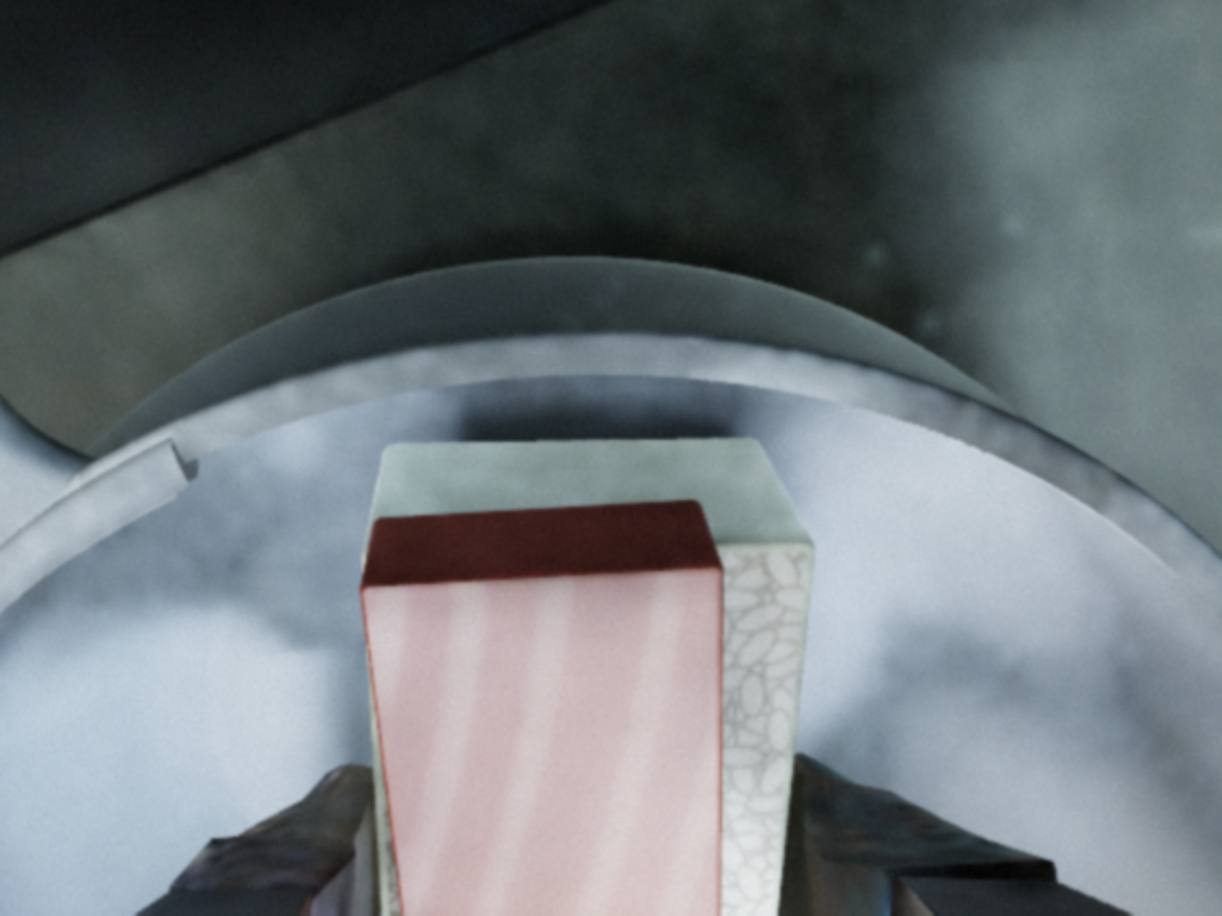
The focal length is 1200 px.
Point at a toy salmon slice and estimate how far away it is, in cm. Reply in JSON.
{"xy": [595, 626], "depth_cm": 8.4}
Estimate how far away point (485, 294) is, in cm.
8.2
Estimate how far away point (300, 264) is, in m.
0.12
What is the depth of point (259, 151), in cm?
11.7
